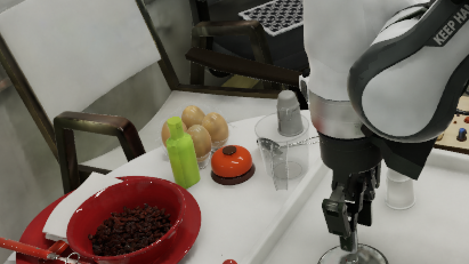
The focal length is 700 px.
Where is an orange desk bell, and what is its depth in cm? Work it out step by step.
Position in the image: (232, 172)
Edge pixels: (211, 165), (254, 165)
Size in pixels = 254 - 211 = 43 px
Actual size ≈ 6.7 cm
Depth = focal length * actual size / size in pixels = 700 * 6.7 / 43 = 109.1 cm
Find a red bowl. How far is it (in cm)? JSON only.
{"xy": [154, 192], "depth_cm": 101.9}
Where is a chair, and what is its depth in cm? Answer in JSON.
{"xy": [113, 39], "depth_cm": 189.9}
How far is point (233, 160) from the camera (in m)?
1.083
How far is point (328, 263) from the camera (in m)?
0.917
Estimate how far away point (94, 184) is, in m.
1.059
